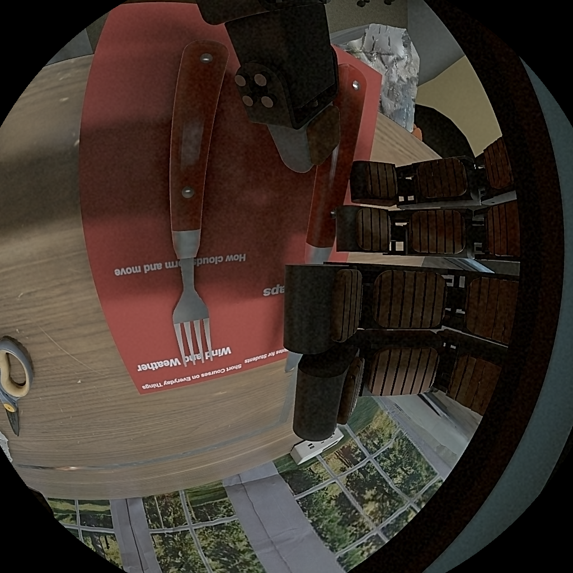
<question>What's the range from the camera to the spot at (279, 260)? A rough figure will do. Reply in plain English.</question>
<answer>5 inches.</answer>
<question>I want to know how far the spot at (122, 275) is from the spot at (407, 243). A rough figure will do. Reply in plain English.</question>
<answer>Around 5 inches.</answer>
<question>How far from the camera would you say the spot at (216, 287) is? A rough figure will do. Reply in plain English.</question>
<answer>5 inches, roughly.</answer>
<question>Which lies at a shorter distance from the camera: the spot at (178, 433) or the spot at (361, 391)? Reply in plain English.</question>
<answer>The nearer one is the spot at (361, 391).</answer>
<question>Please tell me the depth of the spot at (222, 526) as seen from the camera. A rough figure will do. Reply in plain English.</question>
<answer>Roughly 12 inches from the viewpoint.</answer>
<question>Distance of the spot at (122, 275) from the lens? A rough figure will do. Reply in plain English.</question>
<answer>Looks like 4 inches.</answer>
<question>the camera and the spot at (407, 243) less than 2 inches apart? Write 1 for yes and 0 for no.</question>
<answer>0</answer>
